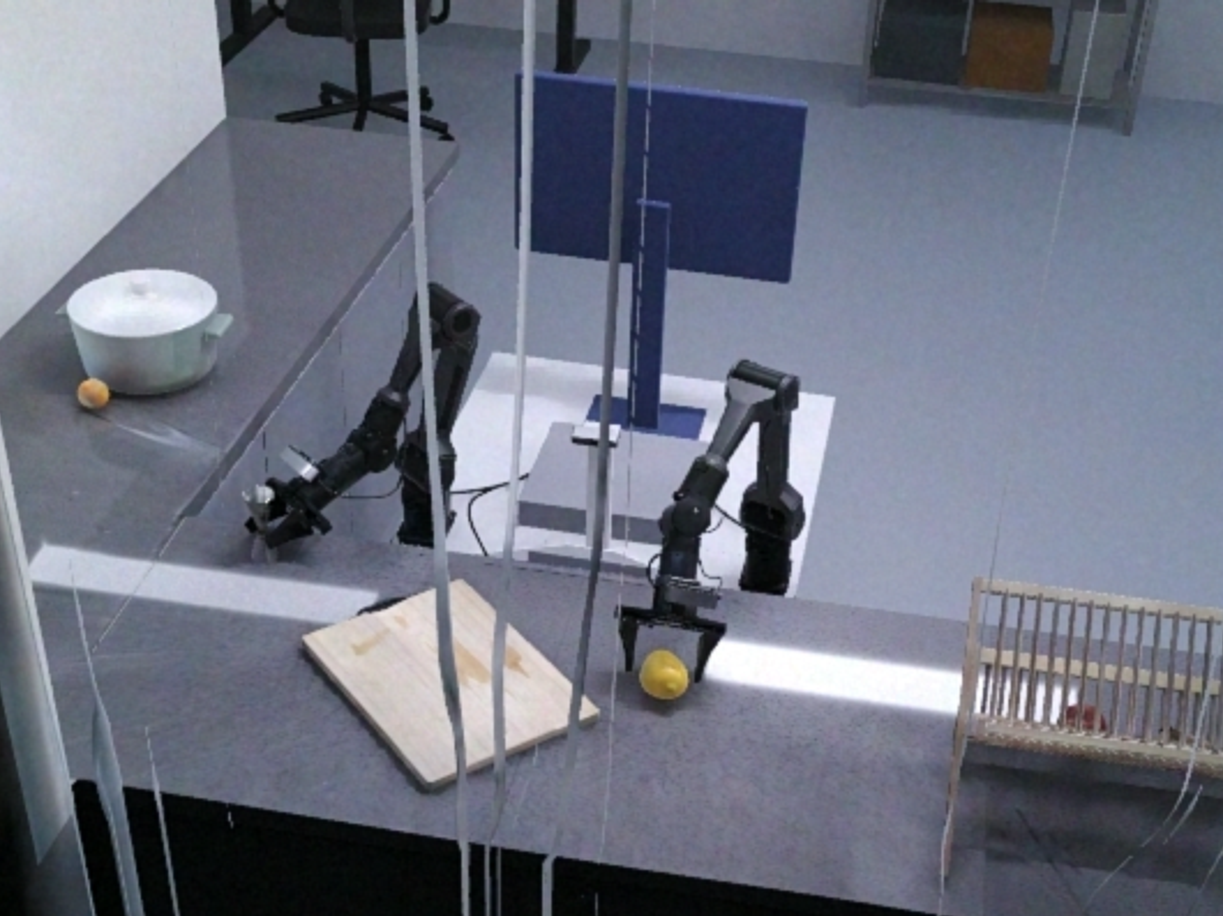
The actual distance between the pot at x=141, y=354 and the pot lid at x=162, y=291 is close to 0.5 ft.
The object referred to as the pot lid is roughly 0.8 ft long.
Of the dish rack at x=995, y=725 and the pot at x=141, y=354, the one nearer the lens is the dish rack.
